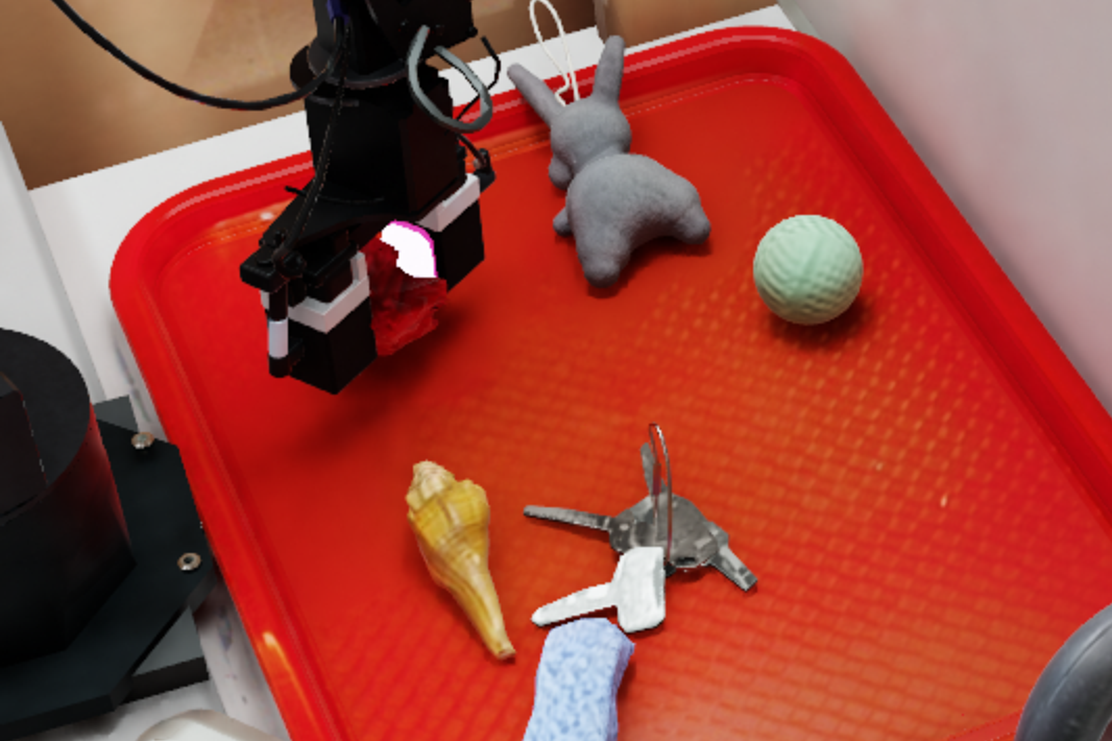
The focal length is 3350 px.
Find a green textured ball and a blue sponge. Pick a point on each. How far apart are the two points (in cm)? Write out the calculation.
Green textured ball: at (810, 287), depth ~ 124.2 cm
Blue sponge: at (591, 687), depth ~ 110.7 cm
Difference across the image ~ 15.0 cm
Depth difference = 124.2 - 110.7 = 13.5 cm
Total distance = sqrt(difference across the image**2 + depth difference**2) = sqrt(15.0**2 + 13.5**2) = 20.2 cm
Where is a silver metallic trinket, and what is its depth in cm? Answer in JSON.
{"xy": [651, 522], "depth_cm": 119.1}
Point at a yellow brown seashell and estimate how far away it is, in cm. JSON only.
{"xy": [466, 510], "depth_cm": 116.8}
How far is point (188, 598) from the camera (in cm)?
115.6
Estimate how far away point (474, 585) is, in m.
1.157
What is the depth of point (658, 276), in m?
1.297
